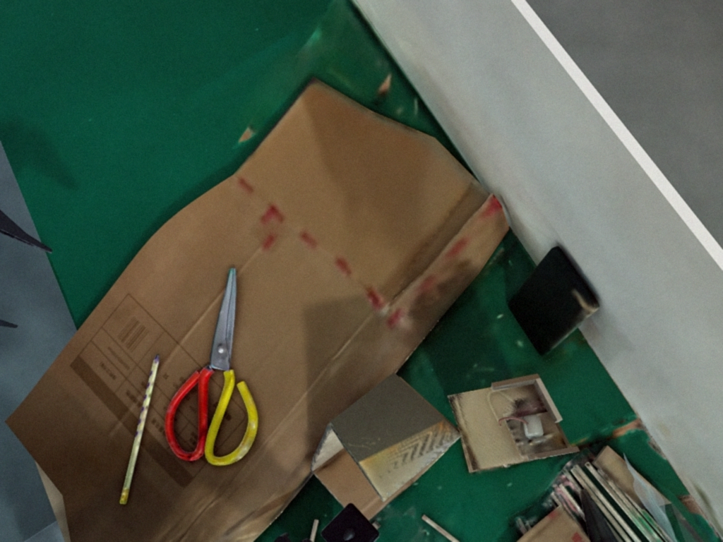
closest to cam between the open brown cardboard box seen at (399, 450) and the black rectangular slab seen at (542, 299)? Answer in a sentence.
Looking at the open brown cardboard box seen at (399, 450) and the black rectangular slab seen at (542, 299), what sits nearer the lens is the open brown cardboard box.
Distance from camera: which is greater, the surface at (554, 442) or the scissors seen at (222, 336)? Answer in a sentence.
Comparing the scissors seen at (222, 336) and the surface at (554, 442), the more distant object is the scissors seen at (222, 336).
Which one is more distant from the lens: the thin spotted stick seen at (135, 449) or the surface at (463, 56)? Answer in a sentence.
Comparing the thin spotted stick seen at (135, 449) with the surface at (463, 56), the object at greater depth is the thin spotted stick seen at (135, 449).
